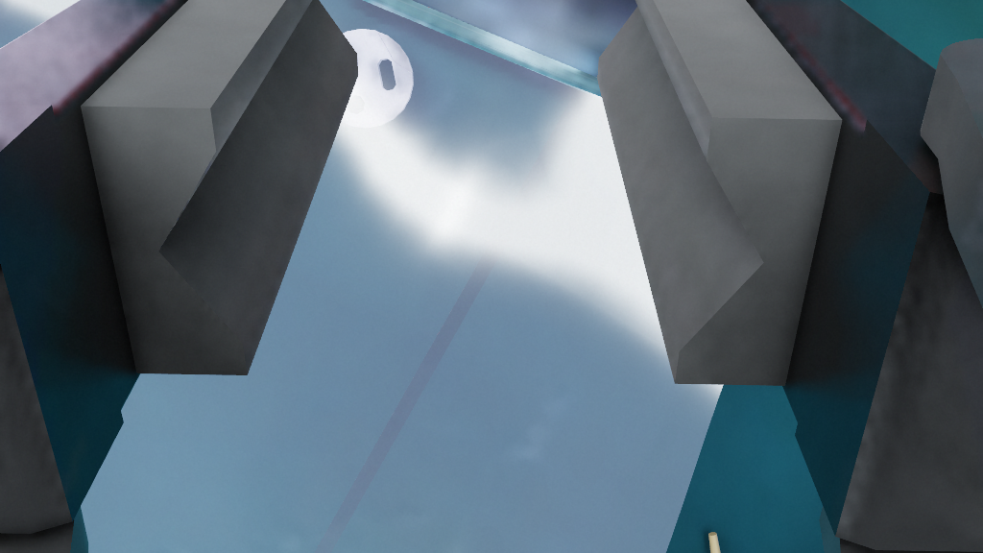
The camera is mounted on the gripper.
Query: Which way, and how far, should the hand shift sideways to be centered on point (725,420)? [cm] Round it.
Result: right 5 cm
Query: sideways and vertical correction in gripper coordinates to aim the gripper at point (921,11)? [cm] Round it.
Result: right 8 cm / down 2 cm
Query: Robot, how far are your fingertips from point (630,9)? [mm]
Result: ~61 mm
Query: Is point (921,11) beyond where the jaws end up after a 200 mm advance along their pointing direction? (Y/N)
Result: N
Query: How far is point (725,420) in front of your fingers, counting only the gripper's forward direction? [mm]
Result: ~39 mm
